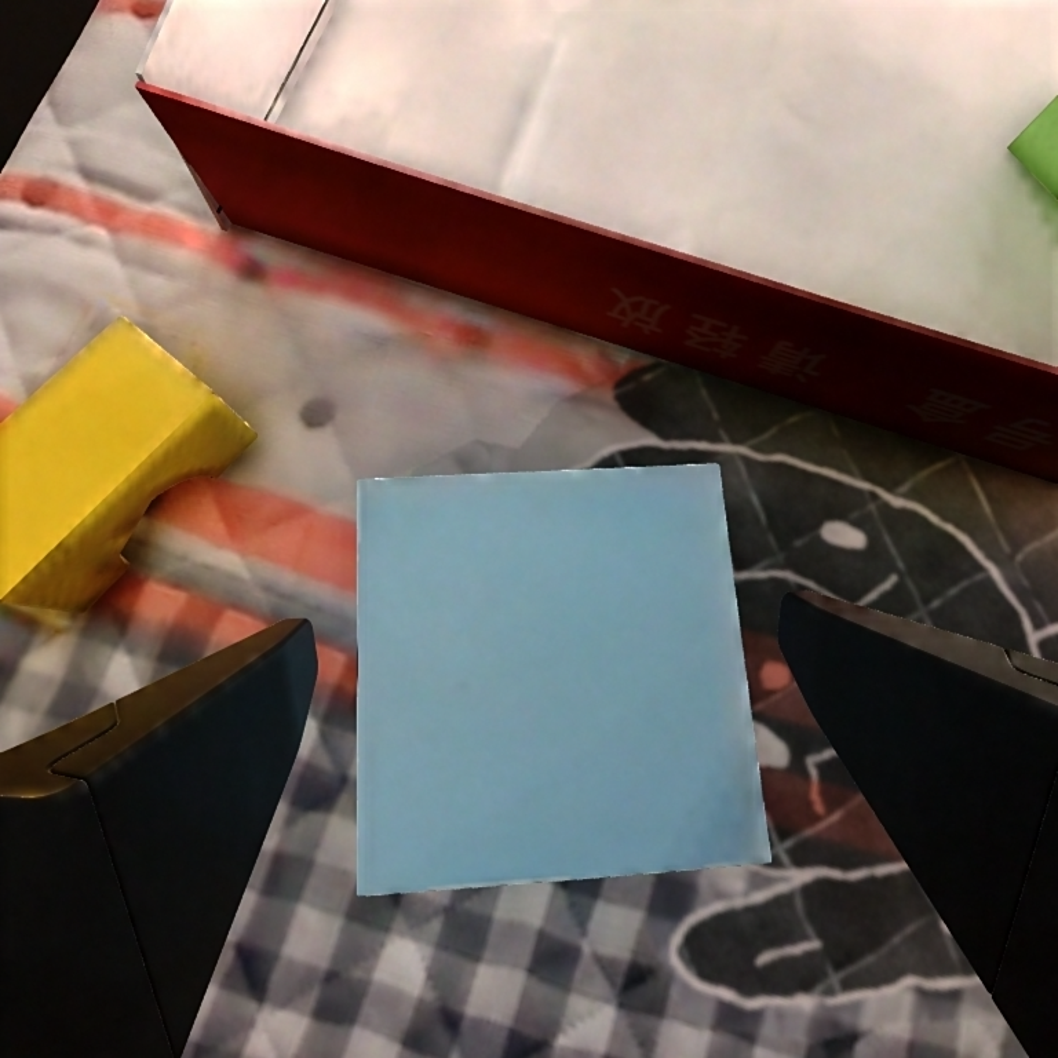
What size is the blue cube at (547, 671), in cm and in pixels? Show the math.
Physical size ≈ 6.0 cm
Edges: (532, 471), (564, 880)
Apparent size = √((564 - 532)² + (880 - 471)²) = 410 px
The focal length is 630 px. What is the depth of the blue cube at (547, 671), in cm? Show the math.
Distance from the camera = focal length · physical size / apparent size = 630 · 6.0 / 410 = 9.2 cm
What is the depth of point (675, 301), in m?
0.144
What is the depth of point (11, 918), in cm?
4.8
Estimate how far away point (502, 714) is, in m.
0.093
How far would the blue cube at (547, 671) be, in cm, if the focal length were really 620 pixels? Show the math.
Distance from the camera = focal length · physical size / apparent size = 620 · 6.0 / 410 = 9.1 cm
